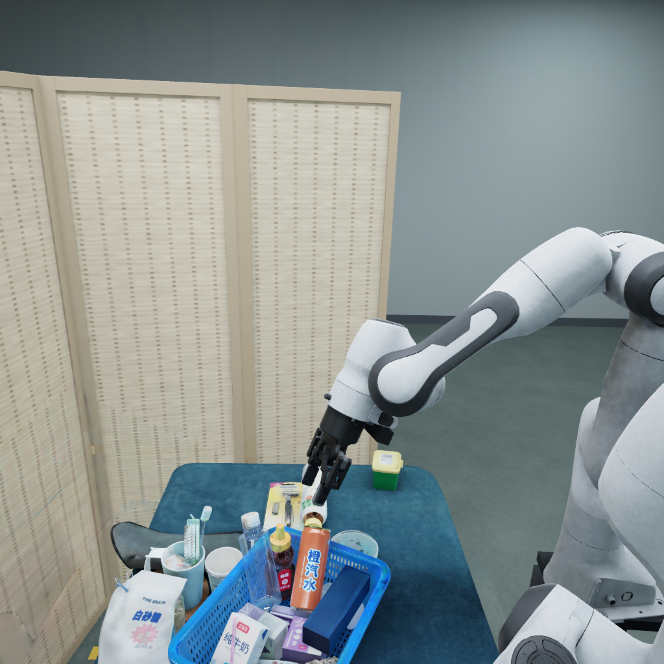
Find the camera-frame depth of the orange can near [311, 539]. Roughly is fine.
Approx. 1.03 meters.
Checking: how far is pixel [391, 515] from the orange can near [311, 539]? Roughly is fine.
Approx. 0.35 meters.
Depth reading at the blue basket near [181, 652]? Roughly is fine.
Approx. 0.87 meters.
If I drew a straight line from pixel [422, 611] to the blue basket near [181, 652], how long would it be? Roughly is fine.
Approx. 0.46 meters.
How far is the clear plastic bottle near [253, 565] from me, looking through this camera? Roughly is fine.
Approx. 1.00 meters.
